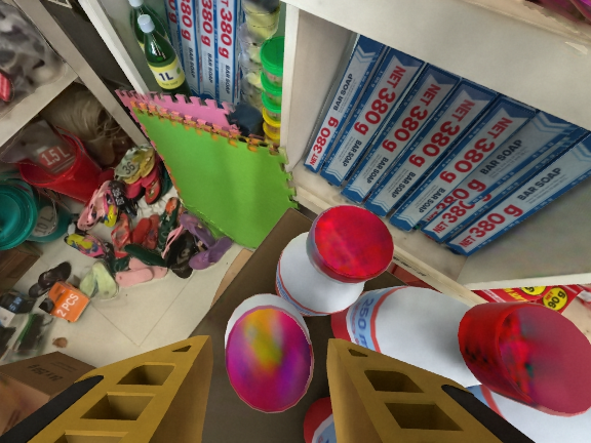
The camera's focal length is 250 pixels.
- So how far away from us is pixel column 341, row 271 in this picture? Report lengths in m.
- 0.081 meters
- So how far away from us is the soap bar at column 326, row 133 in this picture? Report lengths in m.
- 0.655 meters
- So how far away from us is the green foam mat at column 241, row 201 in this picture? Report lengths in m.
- 0.849 meters
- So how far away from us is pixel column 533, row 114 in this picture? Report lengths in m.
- 0.472 meters
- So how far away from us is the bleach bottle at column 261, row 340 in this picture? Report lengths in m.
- 0.072 meters
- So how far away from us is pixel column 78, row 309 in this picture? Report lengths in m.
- 0.959 meters
